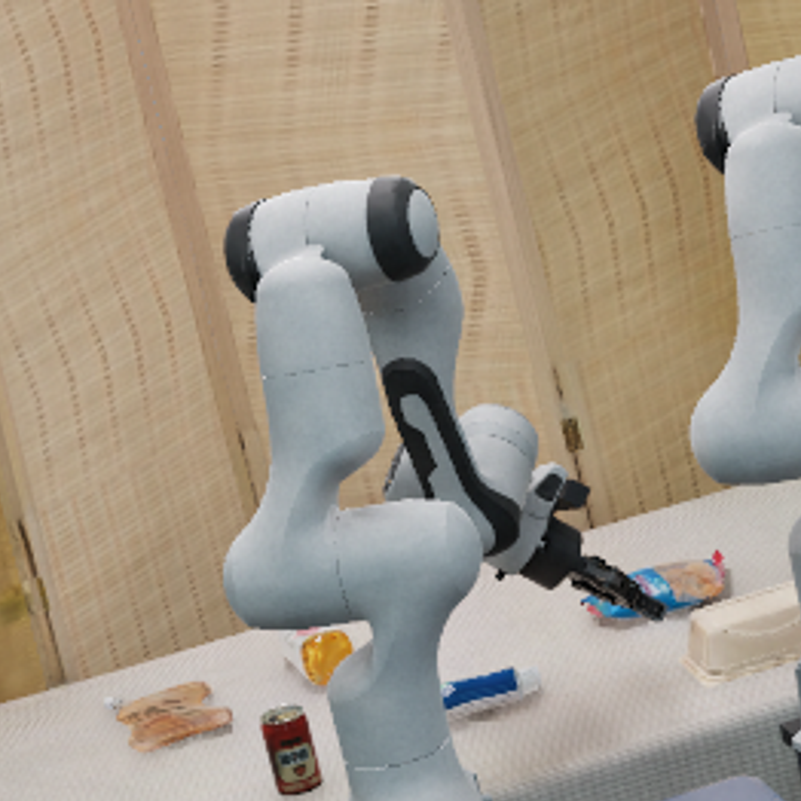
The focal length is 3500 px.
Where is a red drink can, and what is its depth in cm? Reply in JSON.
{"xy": [282, 753], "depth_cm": 380.8}
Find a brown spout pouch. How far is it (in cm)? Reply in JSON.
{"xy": [178, 716], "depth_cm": 411.1}
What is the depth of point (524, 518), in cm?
380.2
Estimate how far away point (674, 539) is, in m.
4.356
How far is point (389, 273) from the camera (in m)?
3.410
